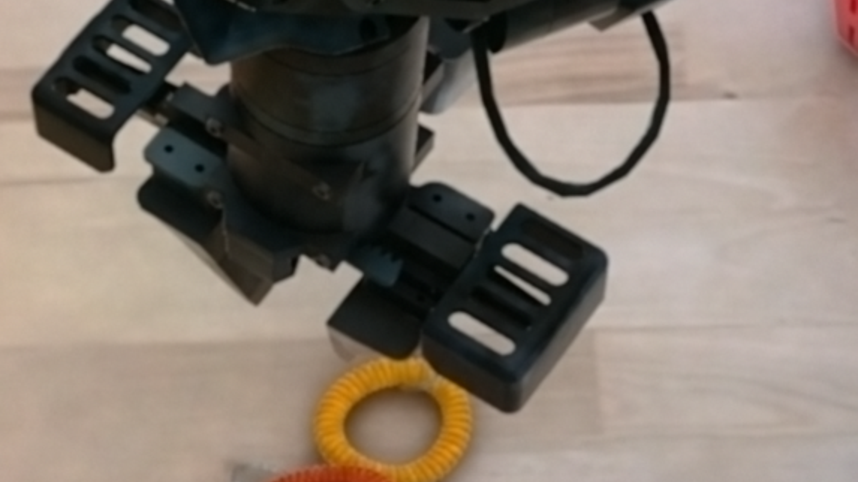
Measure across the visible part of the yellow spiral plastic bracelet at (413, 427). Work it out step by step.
Physical size: about 5.1 cm
Endpoints: (326, 393), (465, 447)
Size in the image = sqrt((465 - 326)^2 + (447 - 393)^2) = 149 px
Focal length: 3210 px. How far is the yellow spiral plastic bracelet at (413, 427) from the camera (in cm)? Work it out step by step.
Distance = focal length * physical size / size in the image = 3210 * 5.1 / 149 = 109.9 cm
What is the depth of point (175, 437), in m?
1.114
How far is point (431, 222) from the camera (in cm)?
98.7
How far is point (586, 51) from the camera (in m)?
1.186
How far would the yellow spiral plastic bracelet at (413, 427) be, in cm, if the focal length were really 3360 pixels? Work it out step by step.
Distance = focal length * physical size / size in the image = 3360 * 5.1 / 149 = 115.0 cm
